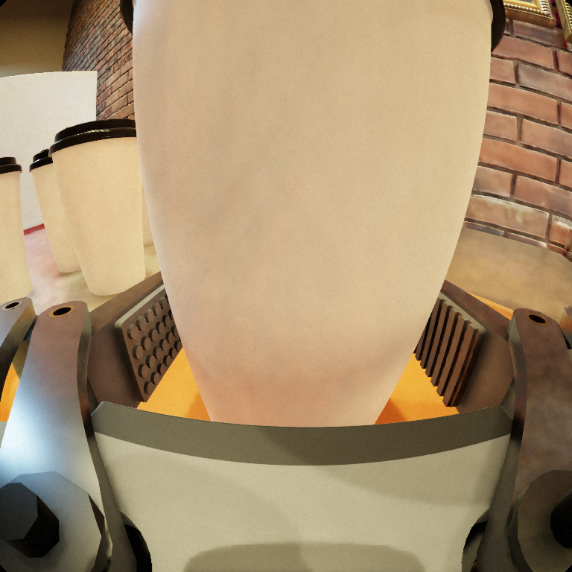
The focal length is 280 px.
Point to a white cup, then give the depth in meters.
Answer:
[115, 167], 0.168 meters

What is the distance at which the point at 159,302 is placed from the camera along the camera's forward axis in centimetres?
6.6

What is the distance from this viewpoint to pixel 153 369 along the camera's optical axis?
62mm

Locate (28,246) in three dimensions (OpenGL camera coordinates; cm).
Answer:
(-54.4, 8.4, -39.7)

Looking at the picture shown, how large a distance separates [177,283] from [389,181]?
1.49 inches

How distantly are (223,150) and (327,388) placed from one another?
4.2 cm

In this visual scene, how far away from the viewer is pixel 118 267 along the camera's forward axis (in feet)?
0.667

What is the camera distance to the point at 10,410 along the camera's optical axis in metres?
0.081

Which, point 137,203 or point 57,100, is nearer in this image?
point 137,203

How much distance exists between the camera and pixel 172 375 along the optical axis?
0.126m

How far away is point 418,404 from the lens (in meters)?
0.109

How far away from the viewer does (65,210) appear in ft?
0.555

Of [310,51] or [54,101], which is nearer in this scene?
[310,51]

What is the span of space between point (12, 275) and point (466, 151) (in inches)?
13.13

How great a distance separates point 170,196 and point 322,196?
0.022 m

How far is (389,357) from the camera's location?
1.91 inches

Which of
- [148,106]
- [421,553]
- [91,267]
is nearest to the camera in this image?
[421,553]

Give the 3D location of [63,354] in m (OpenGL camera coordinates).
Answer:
(-0.030, -0.009, -0.028)
